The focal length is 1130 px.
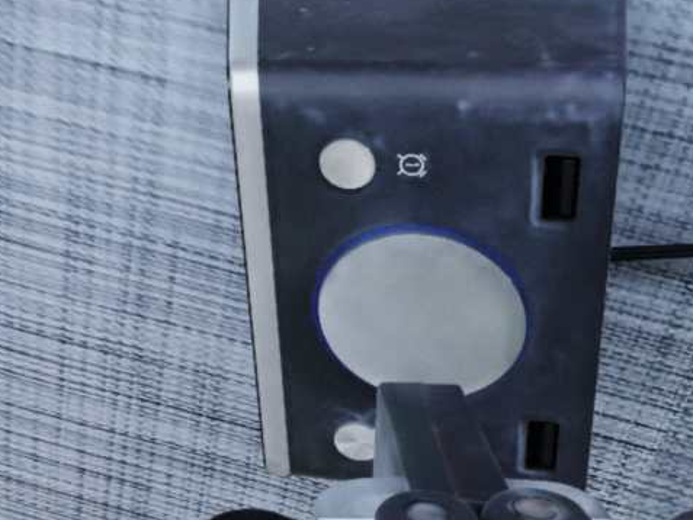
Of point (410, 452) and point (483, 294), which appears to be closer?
point (410, 452)

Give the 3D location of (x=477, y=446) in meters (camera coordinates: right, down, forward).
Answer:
(0.017, 0.024, 0.149)

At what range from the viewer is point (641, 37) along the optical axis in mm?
250

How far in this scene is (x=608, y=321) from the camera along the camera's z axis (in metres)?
0.290

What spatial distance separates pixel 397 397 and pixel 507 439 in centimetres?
7.4

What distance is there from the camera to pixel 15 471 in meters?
0.356

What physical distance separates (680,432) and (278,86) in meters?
0.163

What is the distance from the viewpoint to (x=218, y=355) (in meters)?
0.318

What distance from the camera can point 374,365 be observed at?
22.5cm

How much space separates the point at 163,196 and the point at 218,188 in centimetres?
1.6

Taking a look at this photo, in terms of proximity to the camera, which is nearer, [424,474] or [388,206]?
[424,474]

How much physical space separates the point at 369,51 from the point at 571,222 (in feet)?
0.155

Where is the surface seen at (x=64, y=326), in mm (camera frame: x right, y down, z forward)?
(-81, 19, 321)

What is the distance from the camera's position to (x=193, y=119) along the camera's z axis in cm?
27.9

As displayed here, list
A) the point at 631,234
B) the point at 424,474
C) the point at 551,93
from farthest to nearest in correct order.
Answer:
the point at 631,234, the point at 551,93, the point at 424,474

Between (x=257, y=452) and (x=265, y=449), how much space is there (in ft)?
0.300

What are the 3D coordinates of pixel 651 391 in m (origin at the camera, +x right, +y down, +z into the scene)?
(0.079, 0.034, 0.299)

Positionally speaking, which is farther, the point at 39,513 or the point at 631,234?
the point at 39,513

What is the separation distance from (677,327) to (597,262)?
0.091 metres

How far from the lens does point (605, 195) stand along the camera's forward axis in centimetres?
19.9

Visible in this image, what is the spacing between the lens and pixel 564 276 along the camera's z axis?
209 millimetres

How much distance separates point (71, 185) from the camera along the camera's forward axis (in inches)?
11.63

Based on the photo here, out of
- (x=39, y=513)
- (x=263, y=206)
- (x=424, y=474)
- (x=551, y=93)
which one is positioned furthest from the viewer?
(x=39, y=513)
